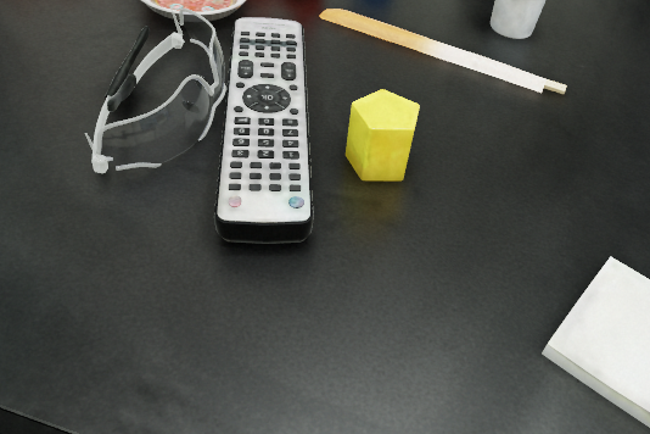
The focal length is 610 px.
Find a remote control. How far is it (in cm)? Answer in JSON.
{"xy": [274, 83], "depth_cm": 38.5}
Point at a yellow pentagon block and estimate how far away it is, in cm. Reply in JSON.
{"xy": [373, 122], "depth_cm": 34.1}
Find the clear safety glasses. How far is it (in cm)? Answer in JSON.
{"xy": [191, 111], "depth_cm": 35.1}
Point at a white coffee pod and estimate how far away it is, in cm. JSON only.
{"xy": [519, 11], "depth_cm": 49.3}
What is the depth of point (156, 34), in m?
0.443
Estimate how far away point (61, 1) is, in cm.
45.6
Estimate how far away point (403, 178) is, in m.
0.373
